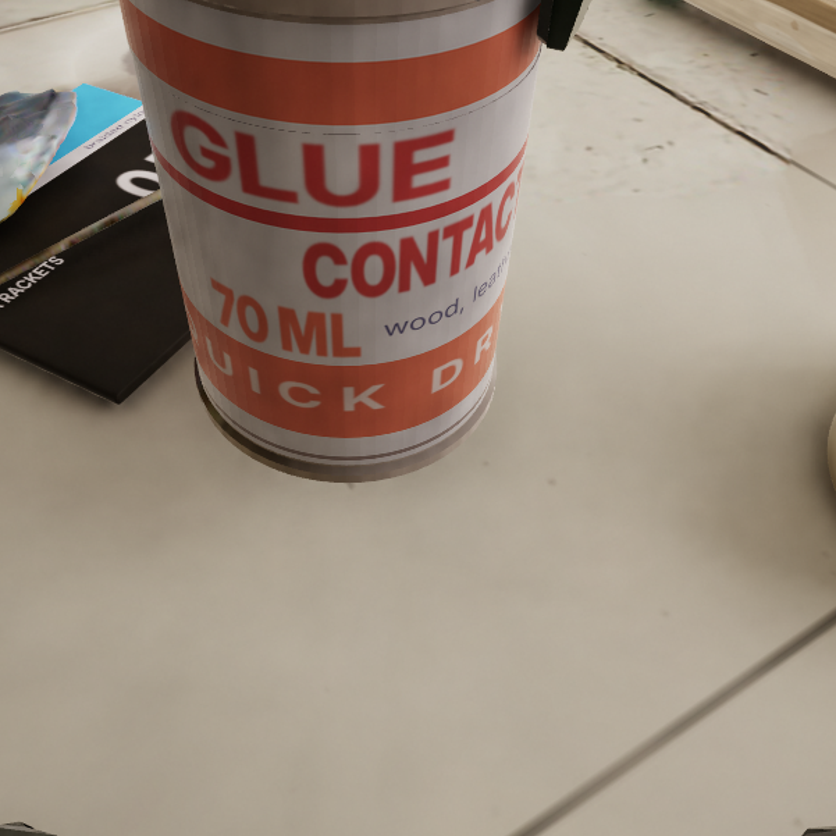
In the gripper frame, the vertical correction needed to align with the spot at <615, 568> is 21 millimeters down.
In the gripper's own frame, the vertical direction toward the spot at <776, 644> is down.
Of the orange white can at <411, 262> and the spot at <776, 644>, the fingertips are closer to the orange white can at <411, 262>.
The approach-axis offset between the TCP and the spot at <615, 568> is 102 millimeters.
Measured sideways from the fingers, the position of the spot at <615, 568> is 48 millimeters to the right.
